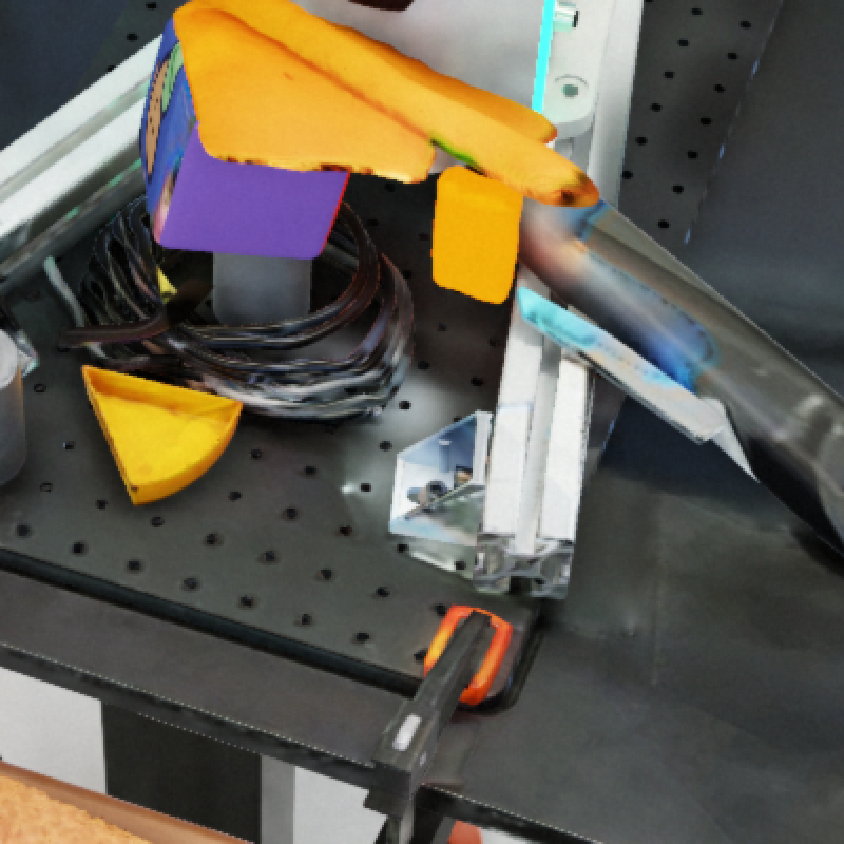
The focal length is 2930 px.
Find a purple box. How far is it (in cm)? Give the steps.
Pixel: (193, 212)
Edge pixels: (143, 105), (308, 259)
Apparent span = √((308 - 143)² + (259 - 105)²) = 226 px
True span ≈ 9.6 cm
Distance from the camera = focal length · true span / apparent span = 2930 · 9.6 / 226 = 124.5 cm
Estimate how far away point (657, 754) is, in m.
1.18
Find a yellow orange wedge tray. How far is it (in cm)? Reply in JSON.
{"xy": [152, 465], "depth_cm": 125.2}
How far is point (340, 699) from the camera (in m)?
1.20
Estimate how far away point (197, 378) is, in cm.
127.6
